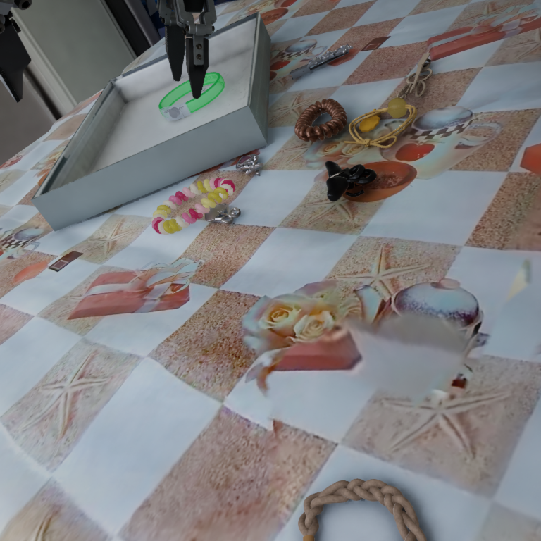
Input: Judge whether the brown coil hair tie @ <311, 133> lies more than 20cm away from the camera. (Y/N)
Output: Y
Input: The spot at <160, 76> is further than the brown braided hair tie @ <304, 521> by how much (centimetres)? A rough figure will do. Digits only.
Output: 55
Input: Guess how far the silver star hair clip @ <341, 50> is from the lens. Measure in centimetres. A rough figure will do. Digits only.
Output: 60
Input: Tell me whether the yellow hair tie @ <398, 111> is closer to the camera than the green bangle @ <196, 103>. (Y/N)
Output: Y
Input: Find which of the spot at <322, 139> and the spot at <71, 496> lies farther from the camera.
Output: spot at <322, 139>
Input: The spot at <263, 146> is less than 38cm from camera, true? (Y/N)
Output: N
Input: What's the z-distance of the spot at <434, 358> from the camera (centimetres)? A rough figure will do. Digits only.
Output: 28
